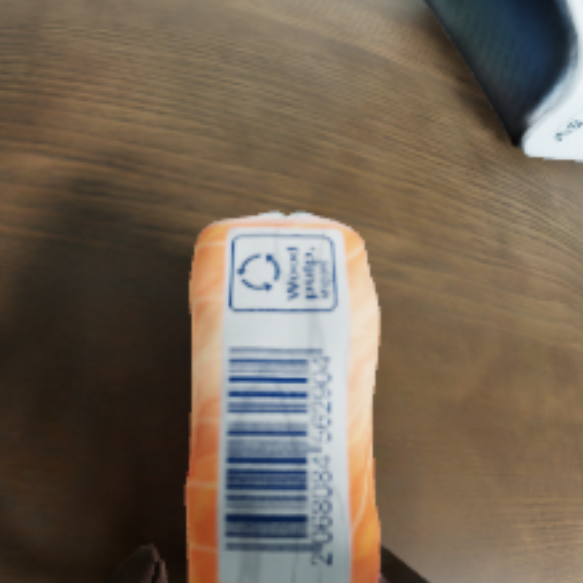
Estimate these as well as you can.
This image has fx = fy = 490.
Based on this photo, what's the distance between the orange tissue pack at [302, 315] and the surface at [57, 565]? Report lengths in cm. 7 cm
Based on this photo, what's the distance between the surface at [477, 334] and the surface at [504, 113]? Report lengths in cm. 10 cm
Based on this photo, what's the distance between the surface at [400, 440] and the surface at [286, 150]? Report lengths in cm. 9 cm
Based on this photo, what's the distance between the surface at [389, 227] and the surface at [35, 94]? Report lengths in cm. 11 cm
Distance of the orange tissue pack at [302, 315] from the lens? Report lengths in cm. 6 cm
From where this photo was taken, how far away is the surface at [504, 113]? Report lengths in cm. 18 cm
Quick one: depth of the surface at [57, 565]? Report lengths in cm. 8 cm
